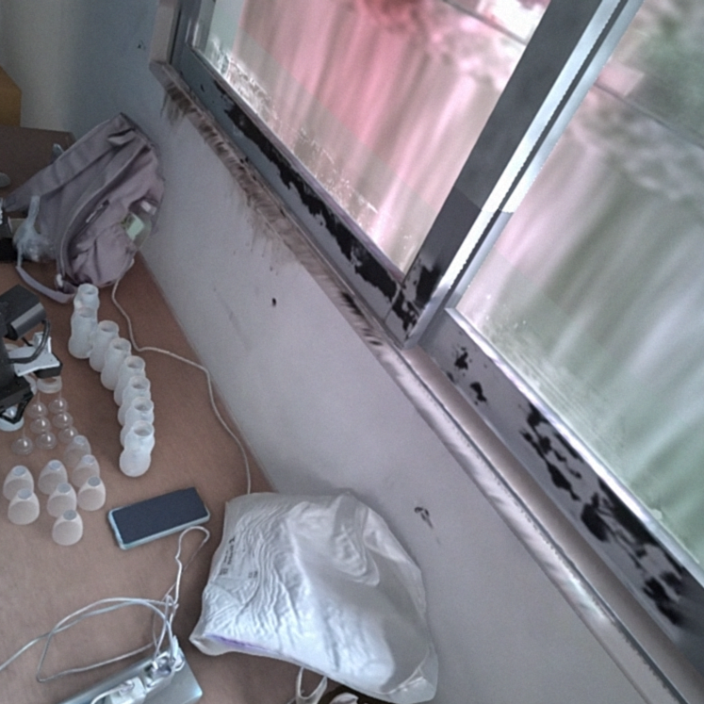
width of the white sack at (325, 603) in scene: 34.5 centimeters
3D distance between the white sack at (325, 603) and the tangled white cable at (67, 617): 35.1 centimeters
